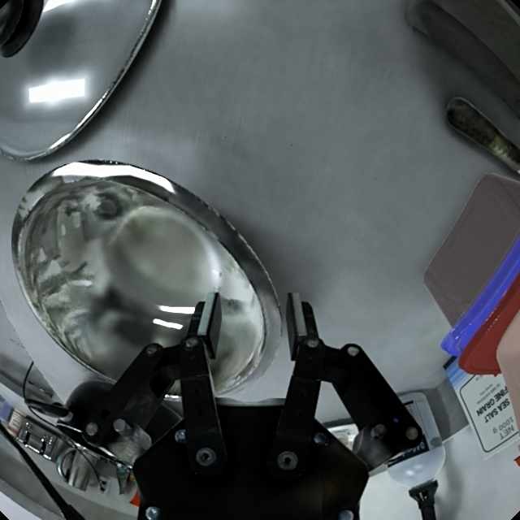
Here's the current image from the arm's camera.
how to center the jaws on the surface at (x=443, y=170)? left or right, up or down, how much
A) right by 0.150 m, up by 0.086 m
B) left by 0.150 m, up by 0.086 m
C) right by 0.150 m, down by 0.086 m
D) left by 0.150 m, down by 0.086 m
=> A
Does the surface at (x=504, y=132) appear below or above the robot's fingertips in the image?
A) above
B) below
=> A
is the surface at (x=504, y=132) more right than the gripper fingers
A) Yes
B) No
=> A
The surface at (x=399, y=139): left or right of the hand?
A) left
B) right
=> B
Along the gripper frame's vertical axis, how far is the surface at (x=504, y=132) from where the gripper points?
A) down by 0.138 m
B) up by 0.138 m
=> B
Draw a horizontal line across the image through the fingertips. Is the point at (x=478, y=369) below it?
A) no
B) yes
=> B
